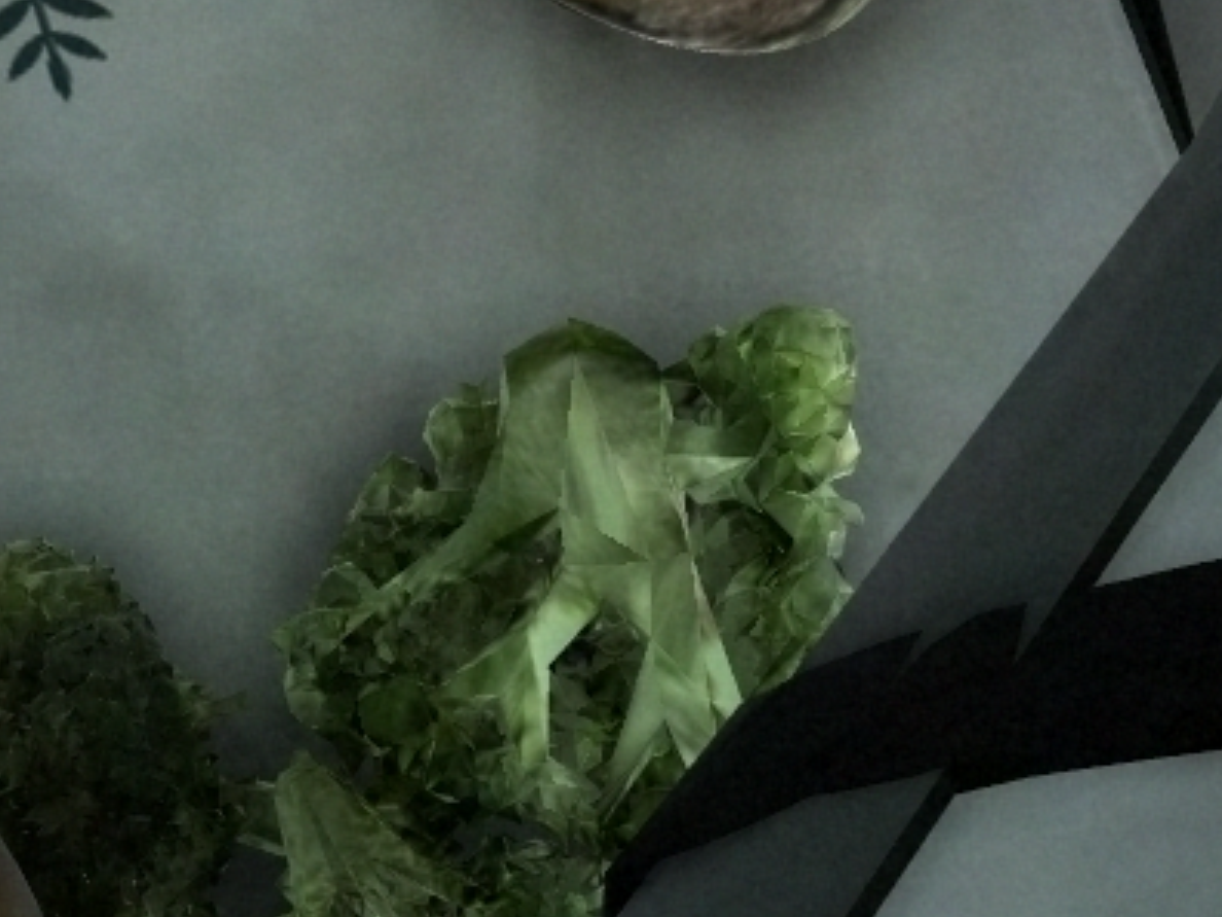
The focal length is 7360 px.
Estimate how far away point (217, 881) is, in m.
0.687
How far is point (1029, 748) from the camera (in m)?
0.264
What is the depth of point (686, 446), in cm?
69.0
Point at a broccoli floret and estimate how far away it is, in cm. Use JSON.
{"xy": [482, 612], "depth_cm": 69.9}
